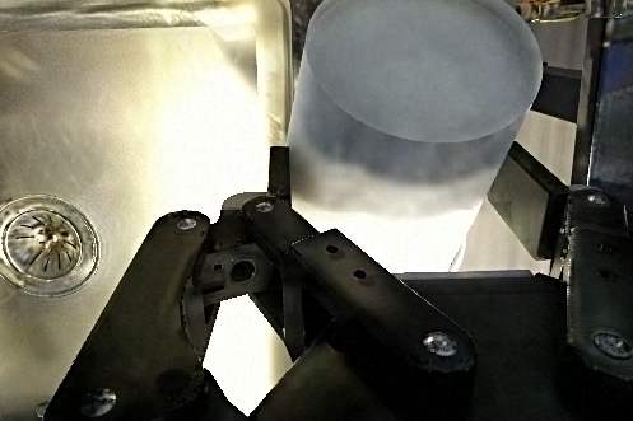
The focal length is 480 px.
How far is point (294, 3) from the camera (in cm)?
32.2
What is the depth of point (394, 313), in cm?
7.8
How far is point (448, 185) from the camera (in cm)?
12.3
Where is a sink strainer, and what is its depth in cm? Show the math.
Position in the image: (35, 247)
Opposite edges: (5, 245), (81, 245)
Size in pixels = 81 − 5 = 76 px
Actual size ≈ 8.3 cm
Depth = focal length × actual size / size in pixels = 480 × 8.3 / 76 = 52.4 cm
